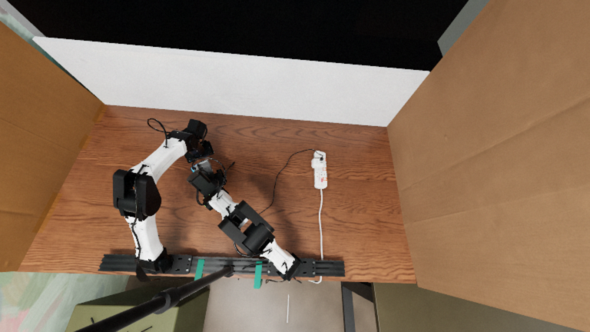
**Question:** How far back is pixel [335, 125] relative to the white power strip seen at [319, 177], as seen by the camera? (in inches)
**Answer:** 6.5

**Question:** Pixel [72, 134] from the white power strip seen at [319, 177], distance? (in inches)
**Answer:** 47.6

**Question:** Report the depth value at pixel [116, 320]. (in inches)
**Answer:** 9.8

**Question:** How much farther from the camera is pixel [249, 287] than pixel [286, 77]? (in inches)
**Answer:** 21.6

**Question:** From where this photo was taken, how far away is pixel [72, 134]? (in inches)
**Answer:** 37.1

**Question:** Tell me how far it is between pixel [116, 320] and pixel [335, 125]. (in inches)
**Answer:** 44.1

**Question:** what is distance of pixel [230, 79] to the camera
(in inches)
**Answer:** 36.0

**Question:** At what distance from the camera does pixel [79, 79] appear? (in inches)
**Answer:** 37.1

